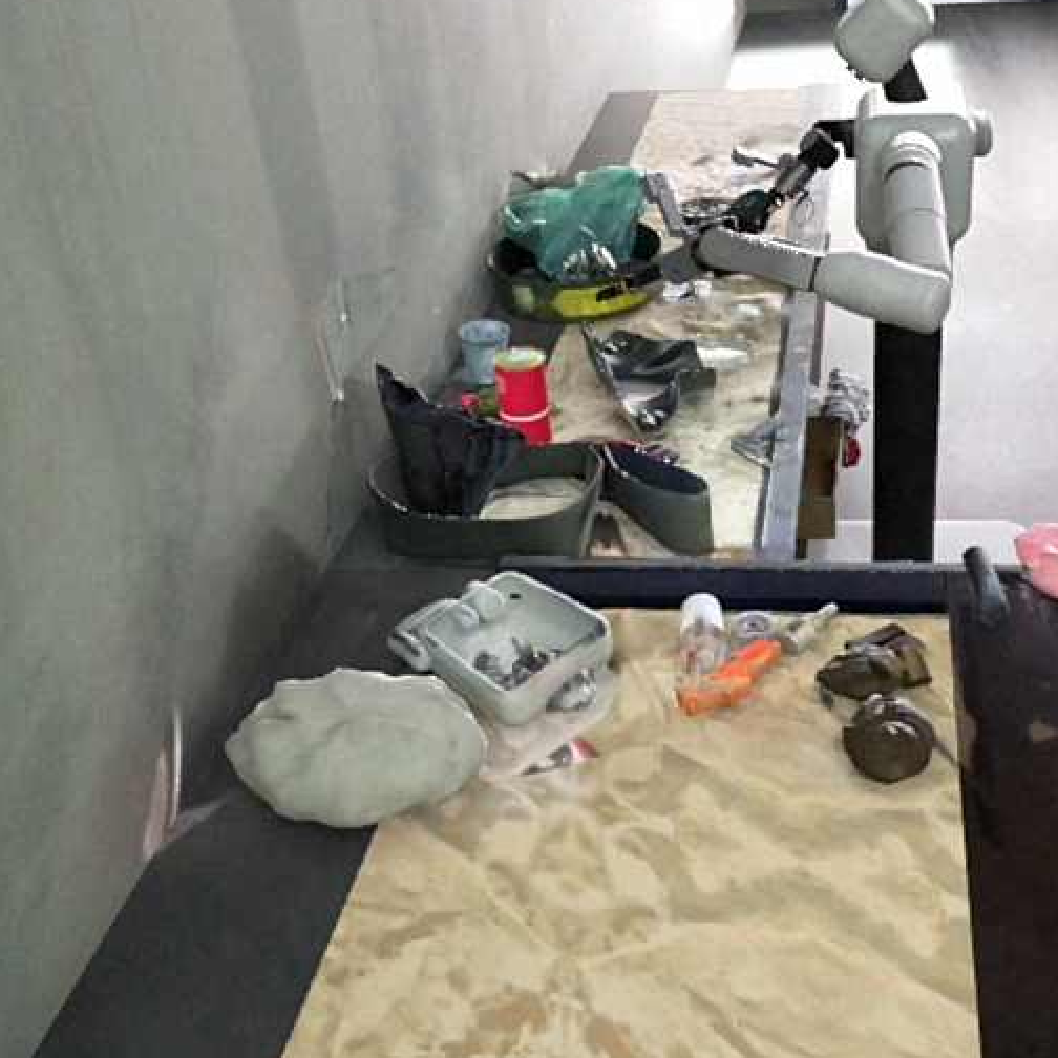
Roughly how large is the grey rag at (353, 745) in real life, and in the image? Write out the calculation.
Physical span ≈ 28.2 cm
Edges: (235, 768), (476, 723)
Span in pixels = sqrt((476 - 235)^2 + (768 - 723)^2) = 245 px
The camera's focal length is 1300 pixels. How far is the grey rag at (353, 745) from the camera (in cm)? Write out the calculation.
Depth = focal length * physical span / span in pixels = 1300 * 28.2 / 245 = 149.6 cm
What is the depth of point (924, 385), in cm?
246.2
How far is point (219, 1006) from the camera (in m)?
1.331
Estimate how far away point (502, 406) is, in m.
2.173
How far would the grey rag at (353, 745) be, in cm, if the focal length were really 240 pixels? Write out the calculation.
Depth = focal length * physical span / span in pixels = 240 * 28.2 / 245 = 27.6 cm
